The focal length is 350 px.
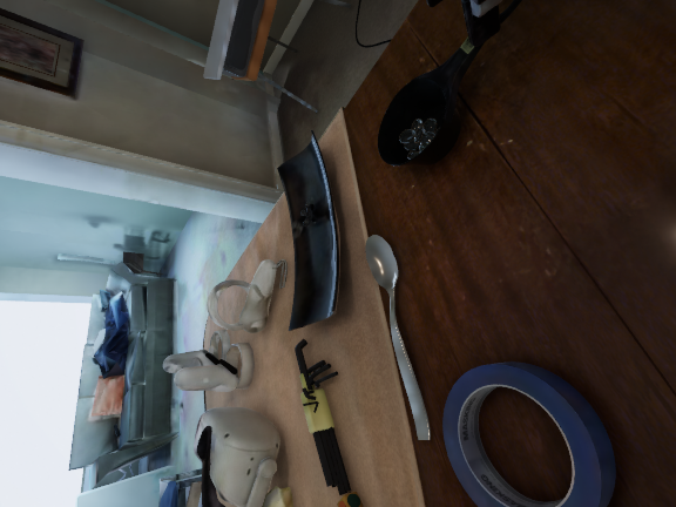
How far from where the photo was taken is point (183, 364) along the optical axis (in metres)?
0.692

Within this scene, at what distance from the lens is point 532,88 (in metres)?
0.290

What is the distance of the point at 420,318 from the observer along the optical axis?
35.2 cm

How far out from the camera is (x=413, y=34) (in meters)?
0.409

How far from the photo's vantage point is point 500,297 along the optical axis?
29.0 cm

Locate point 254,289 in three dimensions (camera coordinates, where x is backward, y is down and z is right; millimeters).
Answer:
(-580, 59, -139)

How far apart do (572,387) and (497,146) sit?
196 mm

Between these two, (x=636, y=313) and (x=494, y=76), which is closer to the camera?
(x=636, y=313)

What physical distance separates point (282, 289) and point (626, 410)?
45.7cm

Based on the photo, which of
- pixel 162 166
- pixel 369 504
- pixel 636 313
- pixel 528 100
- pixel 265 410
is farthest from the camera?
pixel 162 166

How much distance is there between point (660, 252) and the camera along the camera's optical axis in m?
0.215

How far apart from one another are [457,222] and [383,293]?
0.382 feet

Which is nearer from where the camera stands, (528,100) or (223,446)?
(528,100)

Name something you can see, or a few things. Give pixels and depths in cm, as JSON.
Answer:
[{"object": "blue tape roll", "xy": [551, 392], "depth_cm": 23.0}, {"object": "black measuring cup", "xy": [398, 117], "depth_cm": 37.7}, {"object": "metal spoon", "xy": [382, 250], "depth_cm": 39.6}, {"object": "headset", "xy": [252, 448], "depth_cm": 48.4}, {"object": "dark curved tray", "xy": [311, 282], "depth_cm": 47.9}]

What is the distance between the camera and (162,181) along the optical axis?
183.2cm

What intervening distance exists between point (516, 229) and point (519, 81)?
0.413 feet

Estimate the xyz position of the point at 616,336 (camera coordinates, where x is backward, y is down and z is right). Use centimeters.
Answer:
(-22.7, 5.2, 17.6)

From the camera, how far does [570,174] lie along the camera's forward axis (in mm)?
259
